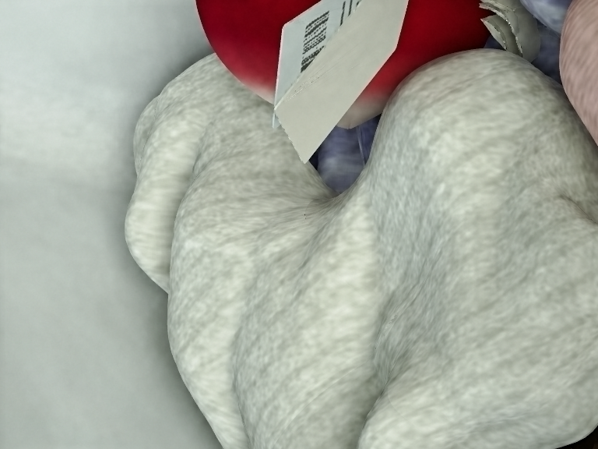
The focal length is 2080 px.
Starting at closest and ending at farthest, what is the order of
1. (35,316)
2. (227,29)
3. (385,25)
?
1. (385,25)
2. (227,29)
3. (35,316)

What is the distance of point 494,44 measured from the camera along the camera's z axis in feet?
1.756

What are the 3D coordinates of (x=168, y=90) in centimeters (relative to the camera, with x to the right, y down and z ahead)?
(-3.8, -3.9, 60.0)

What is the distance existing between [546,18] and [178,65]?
0.151m

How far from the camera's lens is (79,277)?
0.589m

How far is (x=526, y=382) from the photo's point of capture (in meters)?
0.462

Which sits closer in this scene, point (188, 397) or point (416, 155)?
point (416, 155)

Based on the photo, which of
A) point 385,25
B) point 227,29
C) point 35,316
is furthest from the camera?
point 35,316

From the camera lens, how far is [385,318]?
507 millimetres

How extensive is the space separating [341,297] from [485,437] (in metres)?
0.062

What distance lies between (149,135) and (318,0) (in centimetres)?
9.9

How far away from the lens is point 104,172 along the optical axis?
24.97 inches

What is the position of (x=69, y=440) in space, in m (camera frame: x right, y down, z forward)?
(-0.059, 0.055, 0.531)

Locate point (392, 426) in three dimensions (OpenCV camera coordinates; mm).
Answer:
(21, 46, 471)

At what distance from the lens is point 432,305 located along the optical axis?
48.6 cm

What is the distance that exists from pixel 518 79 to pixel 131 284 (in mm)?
148

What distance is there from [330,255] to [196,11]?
0.409 feet

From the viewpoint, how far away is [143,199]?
0.583 m

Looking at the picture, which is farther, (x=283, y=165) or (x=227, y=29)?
(x=283, y=165)

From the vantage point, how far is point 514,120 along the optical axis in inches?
19.64

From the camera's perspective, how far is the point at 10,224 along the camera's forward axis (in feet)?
1.939

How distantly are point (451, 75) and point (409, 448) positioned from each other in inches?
3.81

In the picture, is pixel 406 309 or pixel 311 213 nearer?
pixel 406 309
